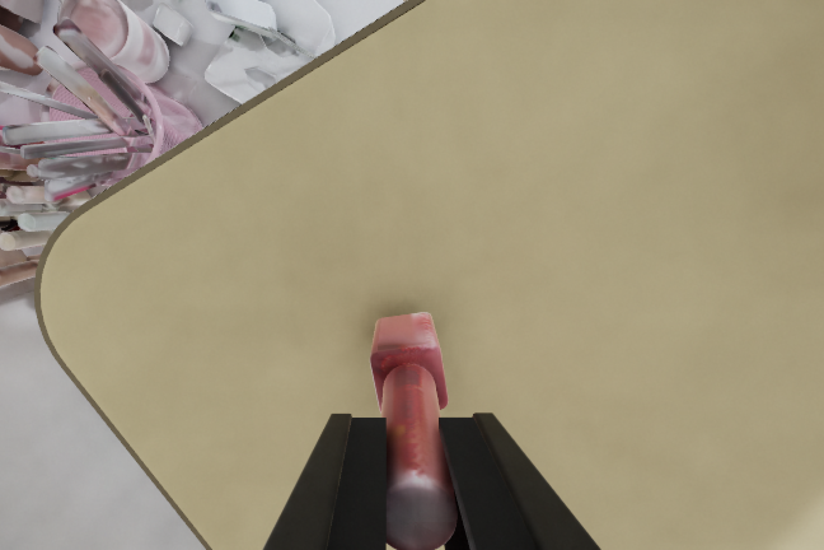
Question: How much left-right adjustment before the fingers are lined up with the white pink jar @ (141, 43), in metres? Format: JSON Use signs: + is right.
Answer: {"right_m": -0.208}

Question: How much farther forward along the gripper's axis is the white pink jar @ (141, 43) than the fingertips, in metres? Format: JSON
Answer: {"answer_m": 0.270}

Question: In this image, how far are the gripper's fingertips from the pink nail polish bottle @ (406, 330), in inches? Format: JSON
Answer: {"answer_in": 1.9}

